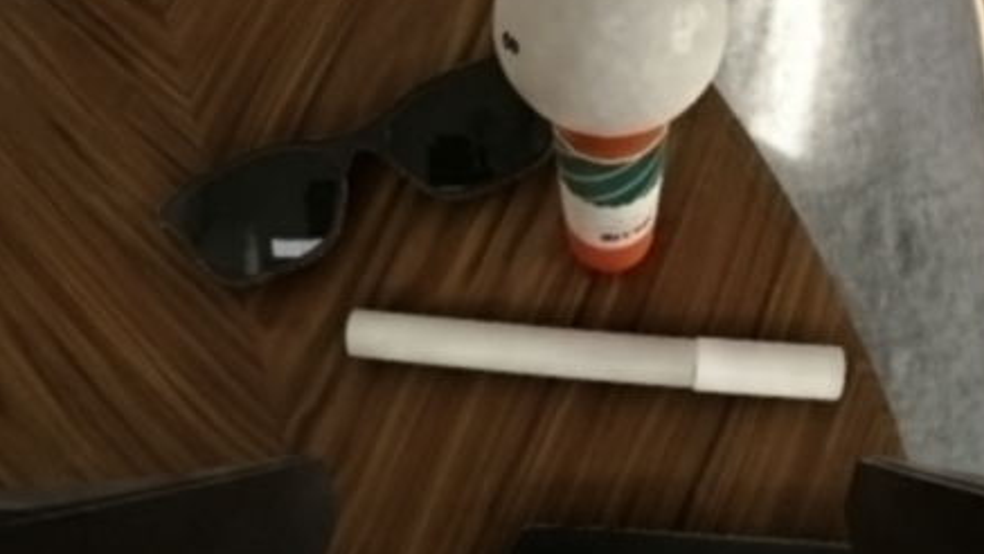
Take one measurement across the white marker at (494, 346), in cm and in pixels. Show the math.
Physical size ~ 10.2 cm
Edges: (346, 333), (695, 364)
Size in the image = sqrt((695 - 346)**2 + (364 - 333)**2) = 350 px
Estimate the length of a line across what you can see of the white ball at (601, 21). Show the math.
Physical size ~ 4.0 cm
Edges: (493, 21), (726, 21)
Size in the image = 726 - 493 = 233 px
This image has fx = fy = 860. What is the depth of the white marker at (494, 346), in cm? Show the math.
Depth = focal length * physical size / size in the image = 860 * 10.2 / 350 = 25.1 cm
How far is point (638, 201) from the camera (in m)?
0.210
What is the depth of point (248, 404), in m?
0.252
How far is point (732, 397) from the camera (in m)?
0.253
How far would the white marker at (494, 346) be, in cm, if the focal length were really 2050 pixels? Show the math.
Depth = focal length * physical size / size in the image = 2050 * 10.2 / 350 = 59.7 cm
